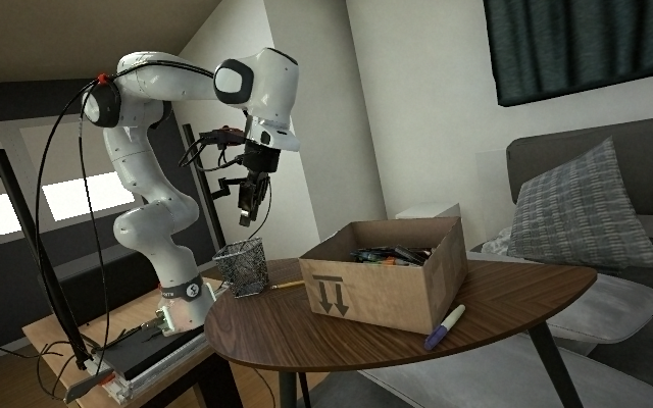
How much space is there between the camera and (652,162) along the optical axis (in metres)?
1.33

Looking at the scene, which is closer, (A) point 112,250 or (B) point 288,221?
(A) point 112,250

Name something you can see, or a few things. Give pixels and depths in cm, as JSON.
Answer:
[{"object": "marker", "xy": [445, 327], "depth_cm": 44.8}, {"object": "brown cardboard box", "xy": [448, 268], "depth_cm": 51.1}, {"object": "grey mesh penholder", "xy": [255, 289], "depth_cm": 73.3}]

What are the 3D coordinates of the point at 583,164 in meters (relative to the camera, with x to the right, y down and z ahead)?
(1.018, -0.156, 1.293)

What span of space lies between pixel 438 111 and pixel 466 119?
0.21 meters

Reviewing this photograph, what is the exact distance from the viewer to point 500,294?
1.673ft

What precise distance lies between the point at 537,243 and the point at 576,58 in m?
0.97

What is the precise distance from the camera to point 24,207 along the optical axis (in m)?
0.92

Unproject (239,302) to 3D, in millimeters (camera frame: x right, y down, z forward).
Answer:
(-193, 218, 723)

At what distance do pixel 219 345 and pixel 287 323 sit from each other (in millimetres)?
121

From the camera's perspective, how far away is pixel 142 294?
4.859 feet

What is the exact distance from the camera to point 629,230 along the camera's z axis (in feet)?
3.69

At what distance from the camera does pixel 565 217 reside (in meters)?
1.27

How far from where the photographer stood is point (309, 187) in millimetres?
2319

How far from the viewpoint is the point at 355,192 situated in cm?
260.5

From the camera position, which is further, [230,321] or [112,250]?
[112,250]

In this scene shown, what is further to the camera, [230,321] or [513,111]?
[513,111]

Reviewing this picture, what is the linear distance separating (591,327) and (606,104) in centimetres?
131.9
